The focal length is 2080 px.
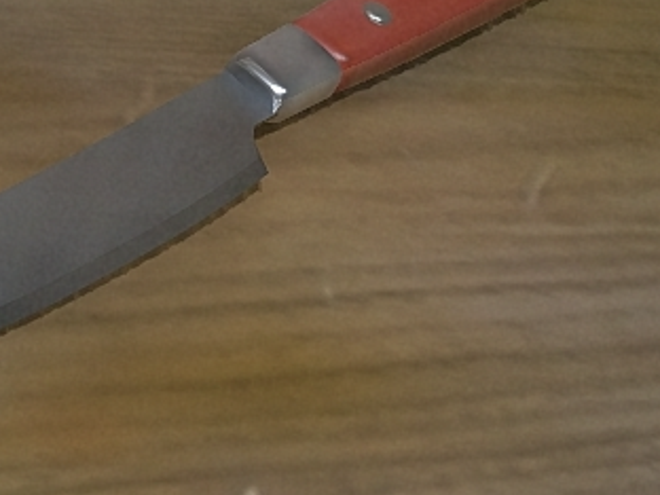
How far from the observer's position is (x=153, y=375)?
0.925 feet

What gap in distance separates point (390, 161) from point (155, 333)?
69mm

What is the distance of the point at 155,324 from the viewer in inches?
11.40

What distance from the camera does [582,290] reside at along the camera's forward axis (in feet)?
1.105

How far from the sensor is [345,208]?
0.328 m

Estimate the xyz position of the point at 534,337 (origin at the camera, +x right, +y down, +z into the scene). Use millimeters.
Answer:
(31, 14, 323)

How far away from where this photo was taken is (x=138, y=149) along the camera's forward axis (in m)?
0.310

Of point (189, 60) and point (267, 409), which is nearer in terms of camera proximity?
point (267, 409)

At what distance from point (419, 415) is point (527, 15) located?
0.398 feet

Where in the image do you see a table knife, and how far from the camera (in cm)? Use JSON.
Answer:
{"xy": [68, 233], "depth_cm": 29.1}

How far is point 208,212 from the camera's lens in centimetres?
30.8

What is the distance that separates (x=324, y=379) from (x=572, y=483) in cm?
3.9

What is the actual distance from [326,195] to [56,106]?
4.5 cm

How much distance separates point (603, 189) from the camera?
36.2 centimetres

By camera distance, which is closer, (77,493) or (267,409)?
(77,493)

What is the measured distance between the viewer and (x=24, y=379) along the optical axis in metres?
0.271

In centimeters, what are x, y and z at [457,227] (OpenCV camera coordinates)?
(2.0, -0.3, 33.6)
